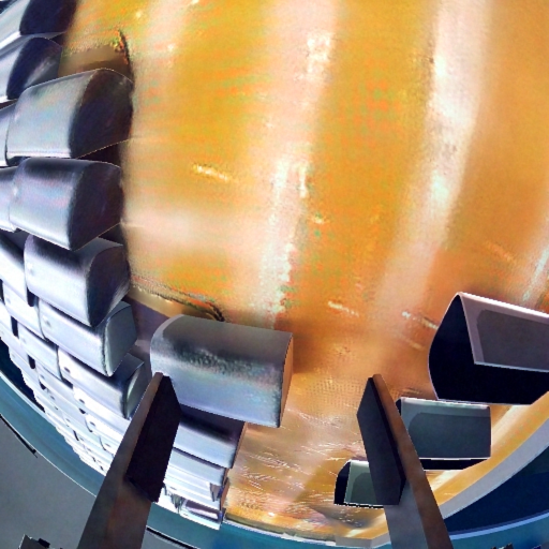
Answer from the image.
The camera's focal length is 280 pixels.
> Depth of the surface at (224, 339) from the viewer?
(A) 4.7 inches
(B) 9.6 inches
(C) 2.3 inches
A
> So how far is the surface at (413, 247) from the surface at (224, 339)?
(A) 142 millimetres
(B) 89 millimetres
B
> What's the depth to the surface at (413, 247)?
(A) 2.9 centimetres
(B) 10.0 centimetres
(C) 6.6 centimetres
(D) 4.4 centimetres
B
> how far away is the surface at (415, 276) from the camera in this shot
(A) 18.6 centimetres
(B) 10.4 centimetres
B
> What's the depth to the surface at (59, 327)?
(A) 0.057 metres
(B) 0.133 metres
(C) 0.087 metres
B
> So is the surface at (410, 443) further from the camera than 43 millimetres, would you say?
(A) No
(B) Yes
B
